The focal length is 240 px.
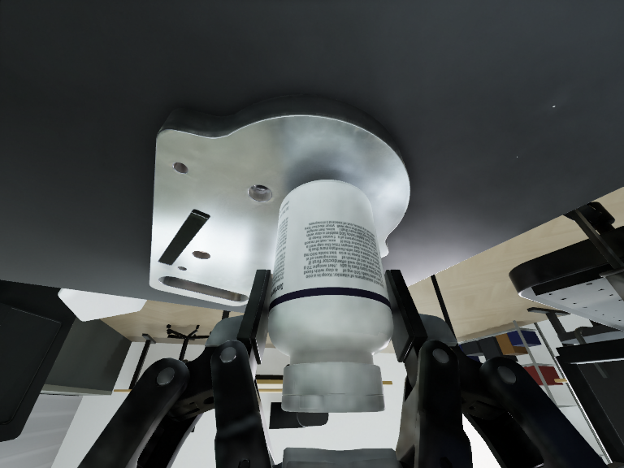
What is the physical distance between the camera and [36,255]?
0.816ft

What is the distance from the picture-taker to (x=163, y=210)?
0.163m

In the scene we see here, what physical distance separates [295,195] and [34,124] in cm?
15.3

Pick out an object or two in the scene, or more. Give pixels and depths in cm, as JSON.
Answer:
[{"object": "white bottle", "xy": [327, 287], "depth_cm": 8.9}]

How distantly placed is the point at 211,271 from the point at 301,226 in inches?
6.56

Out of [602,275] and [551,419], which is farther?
[602,275]

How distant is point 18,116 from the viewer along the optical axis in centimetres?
12.9

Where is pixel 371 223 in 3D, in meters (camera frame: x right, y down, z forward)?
(0.031, -0.005, 0.121)

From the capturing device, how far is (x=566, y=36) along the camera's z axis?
0.338 feet

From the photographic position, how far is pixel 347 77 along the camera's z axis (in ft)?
0.378

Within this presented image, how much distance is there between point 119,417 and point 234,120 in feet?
0.410

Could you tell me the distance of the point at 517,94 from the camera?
123 mm

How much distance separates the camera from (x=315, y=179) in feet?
0.463

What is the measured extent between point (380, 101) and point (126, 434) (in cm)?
16.2

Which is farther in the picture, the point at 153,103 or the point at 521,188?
the point at 521,188

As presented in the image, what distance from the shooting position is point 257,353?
0.307 ft

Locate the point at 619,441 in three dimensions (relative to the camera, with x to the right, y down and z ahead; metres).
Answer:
(0.518, 0.349, 0.398)

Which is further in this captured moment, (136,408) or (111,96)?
(111,96)
